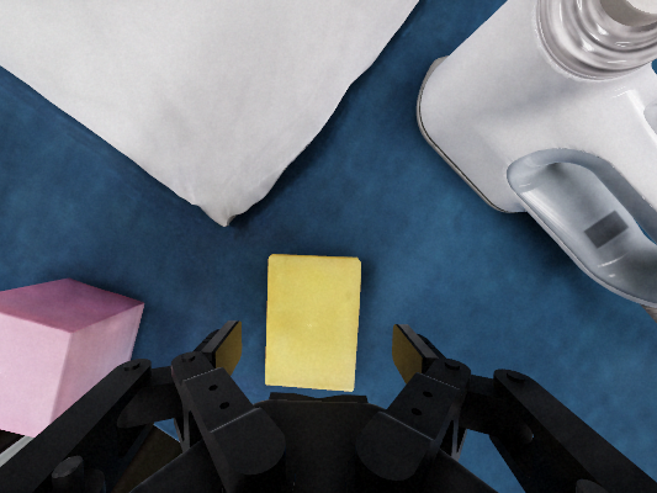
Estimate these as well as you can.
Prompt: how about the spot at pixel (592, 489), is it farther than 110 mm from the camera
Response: no

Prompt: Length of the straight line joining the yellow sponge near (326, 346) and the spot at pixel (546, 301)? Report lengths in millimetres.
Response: Best guess: 184 mm.

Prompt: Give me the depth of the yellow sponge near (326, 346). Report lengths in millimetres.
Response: Its depth is about 182 mm.

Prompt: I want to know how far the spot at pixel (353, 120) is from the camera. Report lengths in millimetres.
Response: Close to 195 mm.

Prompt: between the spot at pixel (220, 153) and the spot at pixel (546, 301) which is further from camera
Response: The spot at pixel (546, 301) is farther.

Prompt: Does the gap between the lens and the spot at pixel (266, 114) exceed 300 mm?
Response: no

